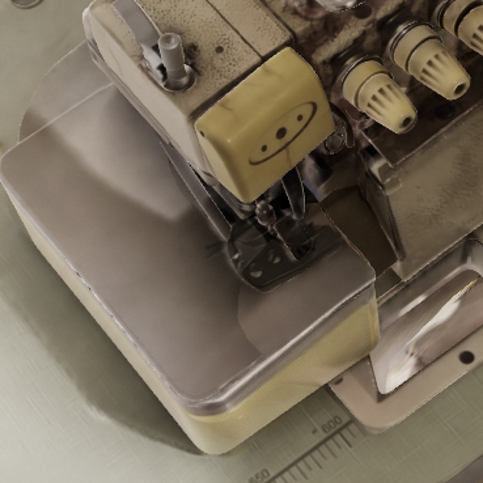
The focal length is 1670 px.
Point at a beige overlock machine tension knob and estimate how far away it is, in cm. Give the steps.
Location: (428, 67)
Opposite edges: (416, 48), (462, 94)
Size in the image = sqrt((462 - 416)^2 + (94 - 48)^2) = 65 px
Actual size ≈ 3.1 cm
Depth = focal length * actual size / size in the image = 1670 * 3.1 / 65 = 79.6 cm
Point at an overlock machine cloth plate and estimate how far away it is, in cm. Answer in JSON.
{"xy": [322, 293], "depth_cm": 84.9}
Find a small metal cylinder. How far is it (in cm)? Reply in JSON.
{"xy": [172, 46], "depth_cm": 76.6}
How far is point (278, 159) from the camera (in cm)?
80.1
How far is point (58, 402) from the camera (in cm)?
95.5
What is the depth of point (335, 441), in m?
0.912
